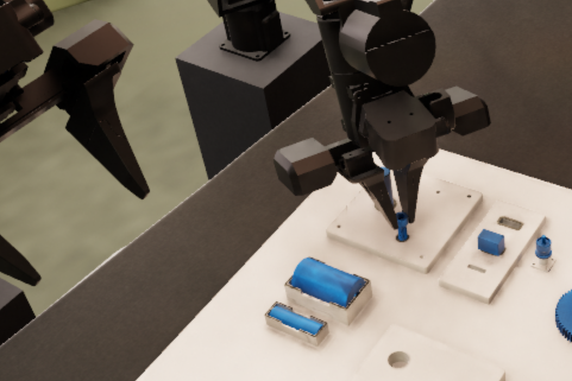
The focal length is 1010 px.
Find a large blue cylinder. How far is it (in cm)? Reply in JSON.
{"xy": [315, 274], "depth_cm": 87.4}
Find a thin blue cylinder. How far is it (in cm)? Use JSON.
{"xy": [284, 313], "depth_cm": 86.7}
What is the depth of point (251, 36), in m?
1.194
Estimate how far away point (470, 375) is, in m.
0.800
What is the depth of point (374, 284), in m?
0.902
